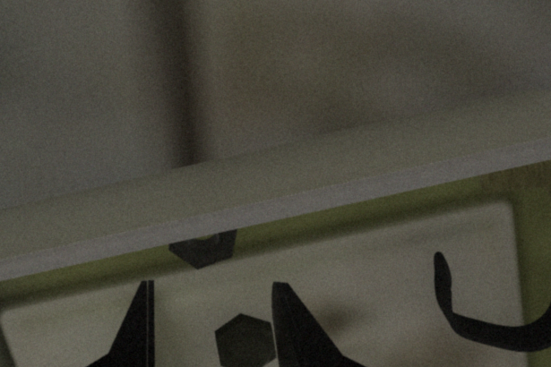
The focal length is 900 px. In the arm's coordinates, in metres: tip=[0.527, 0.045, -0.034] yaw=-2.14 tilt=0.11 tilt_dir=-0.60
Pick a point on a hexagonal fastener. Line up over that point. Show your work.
Hexagonal fastener: at (241, 353)
Spot straight below the gripper: (204, 225)
Offset right in the picture ≈ 0.009 m
Offset up in the picture ≈ -0.027 m
Picture right, in the arm's axes = (cos(yaw), sin(yaw)) = (cos(-2.14), sin(-2.14)) = (-0.539, -0.842)
Picture up, in the arm's axes = (-sin(yaw), cos(yaw)) = (0.842, -0.539)
Move = offset right × picture right + offset up × picture up = 0.009 × (-0.539, -0.842) + (-0.027) × (0.842, -0.539) = (-0.028, 0.007) m
New position = tip + move = (0.527, 0.045) + (-0.028, 0.007) = (0.499, 0.052) m
Length of the move = √((-0.028)² + 0.007²) = 0.029 m
Lined up before moving (within 0.02 m)? 0.029 ≥ 0.02, so no
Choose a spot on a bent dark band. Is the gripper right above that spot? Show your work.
Bent dark band: at (516, 338)
Spot straight below the gripper: (204, 225)
Offset right in the picture ≈ 0.071 m
Offset up in the picture ≈ -0.025 m
Picture right, in the arm's axes = (cos(yaw), sin(yaw)) = (cos(-2.14), sin(-2.14)) = (-0.539, -0.842)
Picture up, in the arm's axes = (-sin(yaw), cos(yaw)) = (0.842, -0.539)
Move = offset right × picture right + offset up × picture up = 0.071 × (-0.539, -0.842) + (-0.025) × (0.842, -0.539) = (-0.059, -0.046) m
New position = tip + move = (0.527, 0.045) + (-0.059, -0.046) = (0.468, -0.001) m
Length of the move = √((-0.059)² + (-0.046)²) = 0.075 m
Lined up (within 0.02 m)? 0.075 ≥ 0.02, so no
